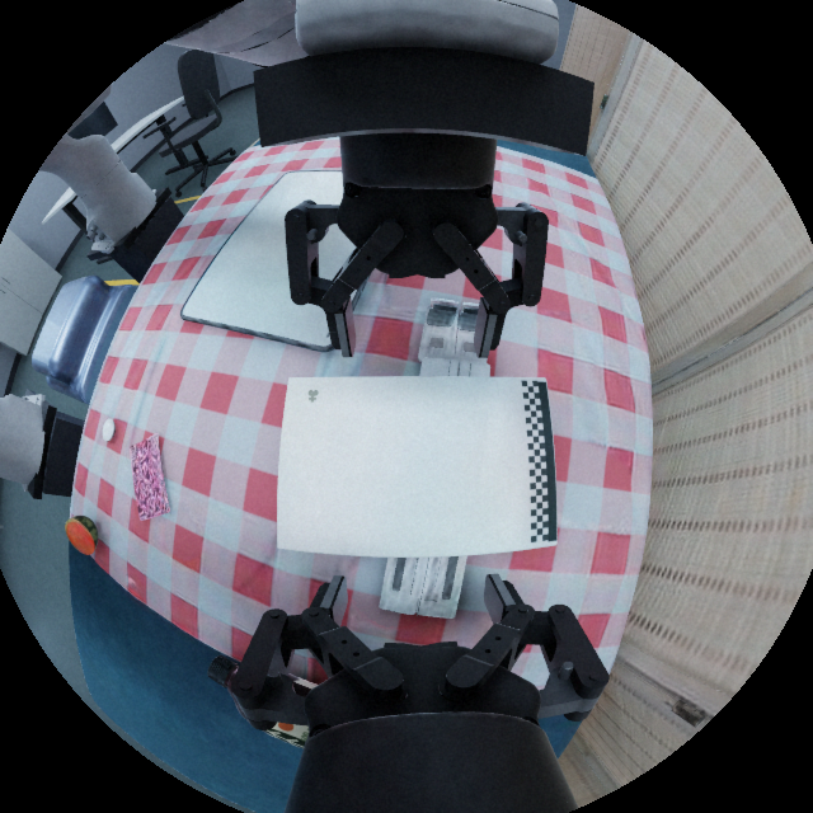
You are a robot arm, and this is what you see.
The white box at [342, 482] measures 0.118 m across.
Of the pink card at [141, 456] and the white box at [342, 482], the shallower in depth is the white box.
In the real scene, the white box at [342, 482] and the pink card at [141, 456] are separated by 0.266 m, point to point.
